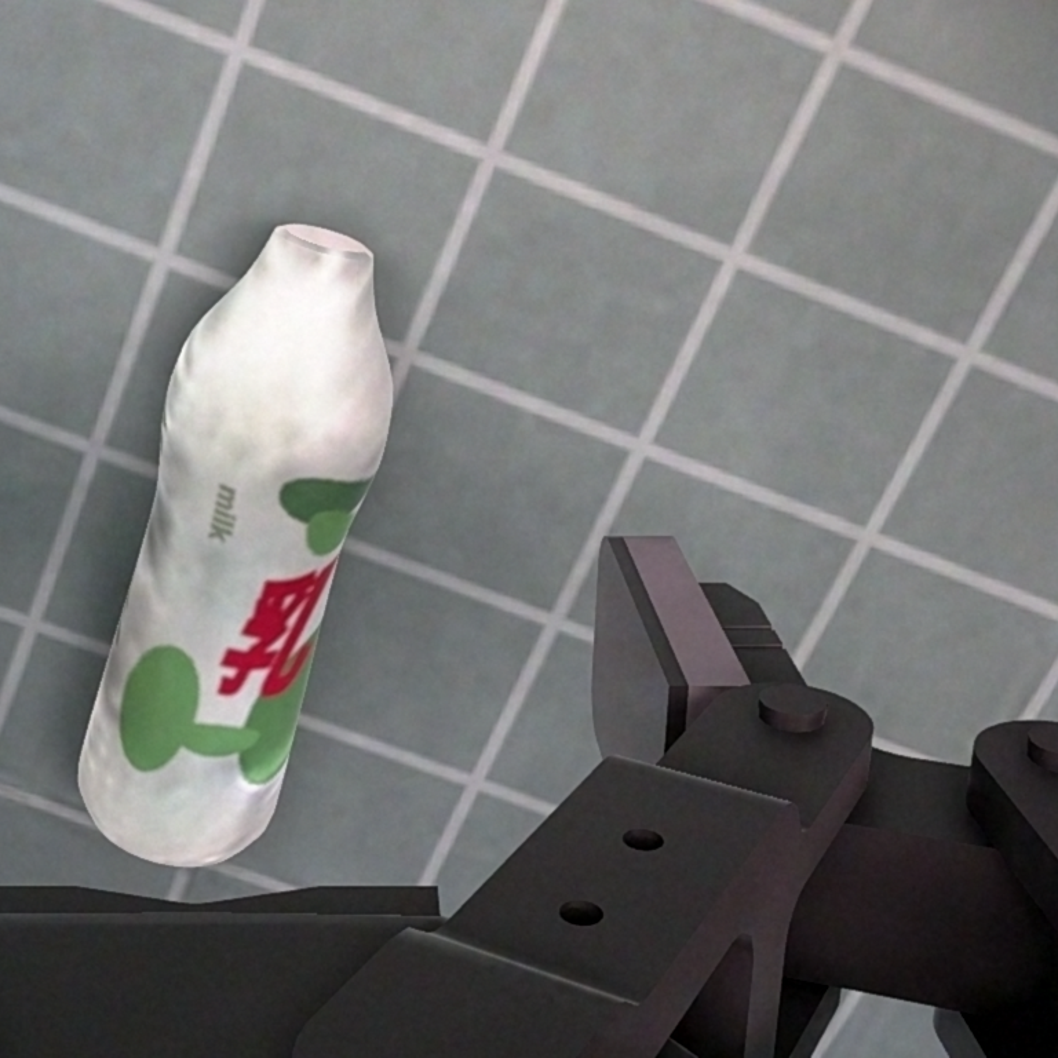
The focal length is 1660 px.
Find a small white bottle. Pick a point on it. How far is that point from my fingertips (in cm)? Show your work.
Where the fingertips would meet: at (256, 619), depth ≈ 17.1 cm
Small white bottle: at (261, 521), depth ≈ 27.7 cm
Ahead = object depth − fingertip depth = 27.7 − 17.1 = 10.6 cm
Right of the fingertips ≈ -0.5 cm
Down from the fingertips ≈ -1.1 cm
Total distance = √(ahead² + right² + down²) = √(10.6² + (-0.5)² + (-1.1)²) = 10.7 cm
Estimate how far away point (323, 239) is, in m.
0.276
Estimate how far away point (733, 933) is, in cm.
9.8
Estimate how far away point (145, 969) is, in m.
0.097
